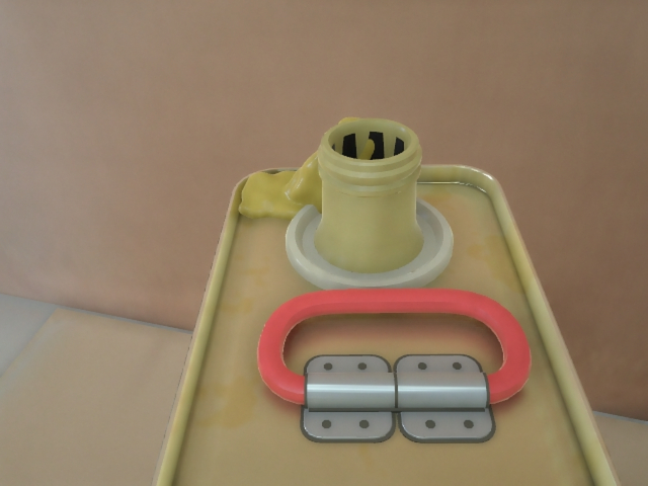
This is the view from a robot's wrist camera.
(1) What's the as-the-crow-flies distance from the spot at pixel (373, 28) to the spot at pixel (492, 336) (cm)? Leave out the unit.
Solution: 19.7
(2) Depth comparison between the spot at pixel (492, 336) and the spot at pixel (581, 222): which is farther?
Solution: spot at pixel (581, 222)
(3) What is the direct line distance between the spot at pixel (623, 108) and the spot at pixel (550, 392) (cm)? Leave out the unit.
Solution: 20.2
